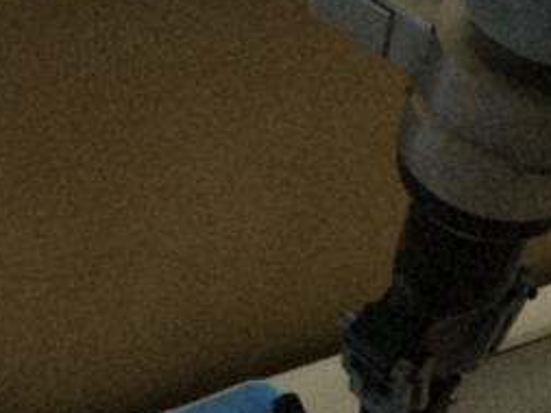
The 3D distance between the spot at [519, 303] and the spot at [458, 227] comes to 105 mm.
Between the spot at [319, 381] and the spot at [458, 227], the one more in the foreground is the spot at [458, 227].
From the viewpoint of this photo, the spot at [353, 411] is 945 mm away.
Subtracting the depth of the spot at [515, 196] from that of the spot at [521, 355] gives 477 mm.
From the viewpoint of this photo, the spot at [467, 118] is 490 mm away.
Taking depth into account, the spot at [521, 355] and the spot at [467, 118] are 514 mm apart.
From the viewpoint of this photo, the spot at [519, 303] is 609 mm away.
